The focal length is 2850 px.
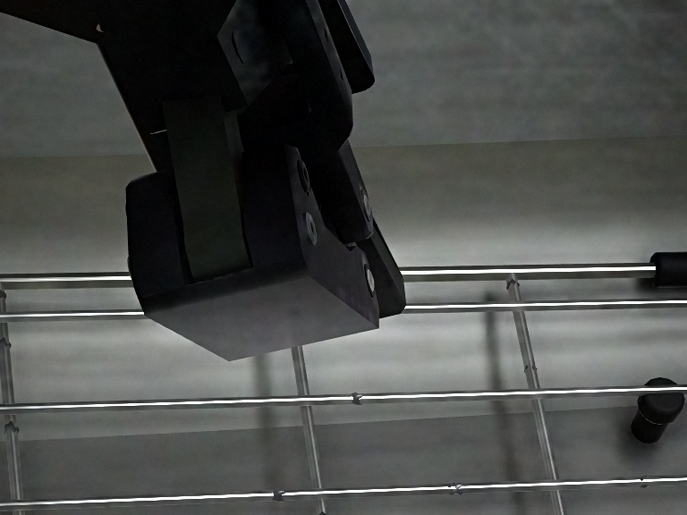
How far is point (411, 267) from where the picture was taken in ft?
2.452

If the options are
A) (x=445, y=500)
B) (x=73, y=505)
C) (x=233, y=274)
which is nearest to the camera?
(x=233, y=274)

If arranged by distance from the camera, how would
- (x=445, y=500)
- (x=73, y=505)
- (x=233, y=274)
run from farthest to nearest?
(x=445, y=500), (x=73, y=505), (x=233, y=274)

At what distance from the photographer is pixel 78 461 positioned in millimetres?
722

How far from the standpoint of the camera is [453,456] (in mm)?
739

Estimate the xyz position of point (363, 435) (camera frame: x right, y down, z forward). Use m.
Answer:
(0.005, 0.046, 0.739)

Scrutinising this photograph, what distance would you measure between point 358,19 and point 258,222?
0.922ft

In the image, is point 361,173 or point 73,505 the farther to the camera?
point 361,173

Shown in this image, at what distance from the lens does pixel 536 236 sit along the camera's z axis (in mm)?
767

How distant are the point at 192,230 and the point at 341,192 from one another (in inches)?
2.20

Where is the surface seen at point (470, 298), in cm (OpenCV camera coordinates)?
(3.4, 1.1, 76.2)

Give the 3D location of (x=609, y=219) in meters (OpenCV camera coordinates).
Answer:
(0.072, -0.010, 0.771)

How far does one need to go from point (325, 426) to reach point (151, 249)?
0.312m

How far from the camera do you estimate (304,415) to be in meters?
0.716

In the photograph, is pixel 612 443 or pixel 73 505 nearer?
pixel 73 505

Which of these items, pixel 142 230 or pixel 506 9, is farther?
pixel 506 9

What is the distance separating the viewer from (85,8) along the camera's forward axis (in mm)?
421

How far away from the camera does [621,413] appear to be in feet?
2.472

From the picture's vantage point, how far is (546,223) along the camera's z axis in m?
0.768

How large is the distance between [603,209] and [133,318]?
0.444 ft

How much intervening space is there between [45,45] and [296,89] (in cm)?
22.9

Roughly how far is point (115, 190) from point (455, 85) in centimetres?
9.2

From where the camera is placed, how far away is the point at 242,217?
16.96 inches
